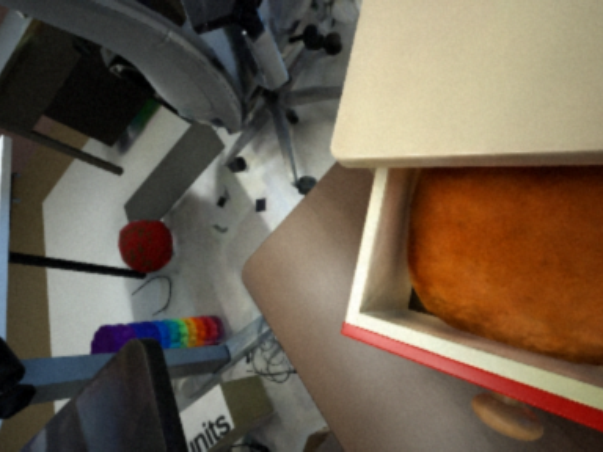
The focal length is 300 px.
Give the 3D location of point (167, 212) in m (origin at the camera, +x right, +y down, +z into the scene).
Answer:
(-0.710, -0.069, 1.531)

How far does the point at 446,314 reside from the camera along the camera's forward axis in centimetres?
13.2

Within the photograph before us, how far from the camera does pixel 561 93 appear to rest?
0.294ft

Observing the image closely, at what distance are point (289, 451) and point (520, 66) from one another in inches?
43.07

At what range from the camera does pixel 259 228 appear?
119.1 centimetres

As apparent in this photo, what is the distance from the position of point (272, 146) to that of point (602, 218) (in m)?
1.241

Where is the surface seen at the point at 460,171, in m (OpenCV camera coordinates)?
(0.069, -0.024, 0.134)

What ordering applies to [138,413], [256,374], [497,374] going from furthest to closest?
[256,374] → [138,413] → [497,374]

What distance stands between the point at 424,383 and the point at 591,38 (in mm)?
175

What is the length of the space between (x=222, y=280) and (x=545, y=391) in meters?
1.214

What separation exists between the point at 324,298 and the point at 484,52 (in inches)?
6.89

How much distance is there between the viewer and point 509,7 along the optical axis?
0.103 meters

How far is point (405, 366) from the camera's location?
18.9 cm

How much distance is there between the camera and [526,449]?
0.503 ft

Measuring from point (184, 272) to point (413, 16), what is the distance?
1.389m

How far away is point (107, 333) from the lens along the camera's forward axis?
81.2 cm

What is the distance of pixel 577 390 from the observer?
3.26 inches

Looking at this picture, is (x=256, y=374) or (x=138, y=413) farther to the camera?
(x=256, y=374)

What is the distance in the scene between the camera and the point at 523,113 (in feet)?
0.306

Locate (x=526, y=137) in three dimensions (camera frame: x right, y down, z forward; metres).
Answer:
(0.066, -0.026, 0.091)

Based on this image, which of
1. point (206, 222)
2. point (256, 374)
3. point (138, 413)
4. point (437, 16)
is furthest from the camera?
point (206, 222)

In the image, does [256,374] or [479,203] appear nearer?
[479,203]
